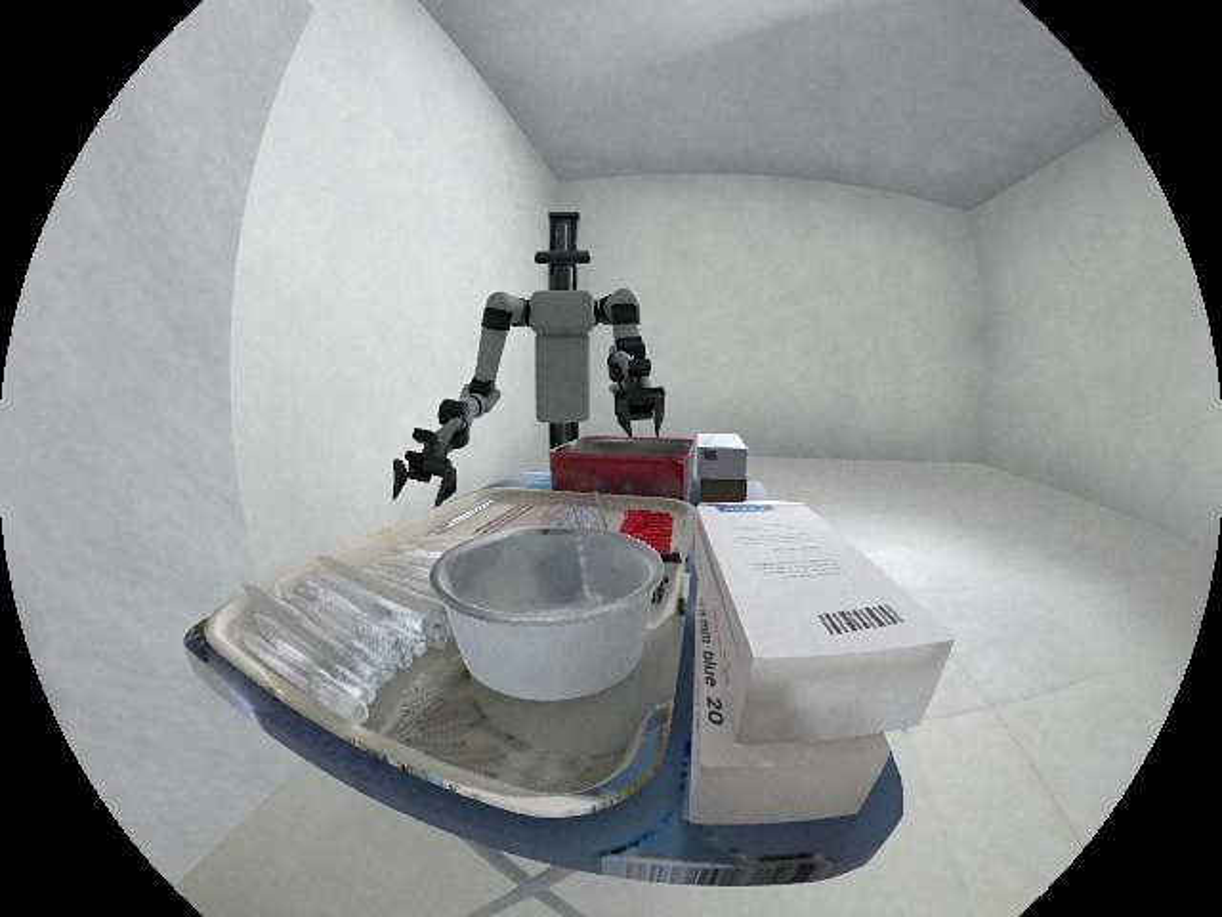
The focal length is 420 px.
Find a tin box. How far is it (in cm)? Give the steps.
Position in the image: (629, 469)
Endpoints: (550, 461), (692, 470)
Size in the image = sqrt((692 - 550)^2 + (470 - 461)^2) = 142 px
Real size ≈ 16.8 cm
Distance = focal length * real size / size in the image = 420 * 16.8 / 142 = 49.7 cm
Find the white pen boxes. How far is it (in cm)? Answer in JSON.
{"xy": [791, 583], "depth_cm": 13.4}
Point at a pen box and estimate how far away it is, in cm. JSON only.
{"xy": [810, 793], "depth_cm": 9.2}
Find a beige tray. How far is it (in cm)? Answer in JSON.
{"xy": [575, 763], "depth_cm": 12.8}
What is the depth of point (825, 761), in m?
0.090
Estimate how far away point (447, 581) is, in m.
0.196
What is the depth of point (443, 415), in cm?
90.3
